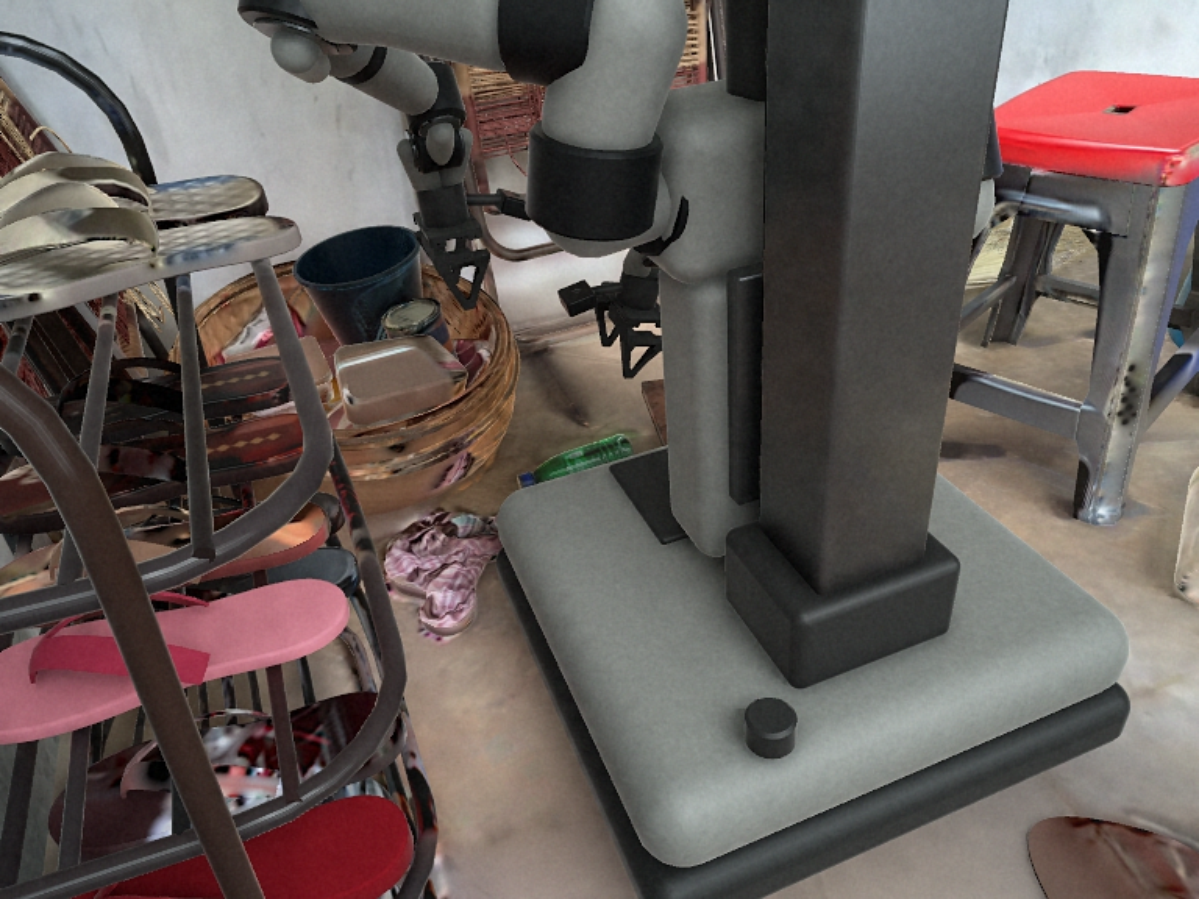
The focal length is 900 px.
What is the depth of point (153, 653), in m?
0.403
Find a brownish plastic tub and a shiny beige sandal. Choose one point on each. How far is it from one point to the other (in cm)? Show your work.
Brownish plastic tub: at (406, 389), depth ≈ 120.5 cm
Shiny beige sandal: at (113, 253), depth ≈ 67.5 cm
Gap in the image plane ≈ 12.6 cm
Depth gap = 120.5 − 67.5 = 53.0 cm
Straight-line distance = √(gap in the image plane² + depth gap²) = √(12.6² + 53.0²) = 54.5 cm
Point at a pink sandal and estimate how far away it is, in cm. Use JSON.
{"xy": [275, 631], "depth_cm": 60.4}
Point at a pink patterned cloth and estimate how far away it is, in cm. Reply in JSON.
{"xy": [450, 557], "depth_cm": 120.7}
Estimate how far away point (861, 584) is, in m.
0.720
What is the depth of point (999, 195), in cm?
109.6
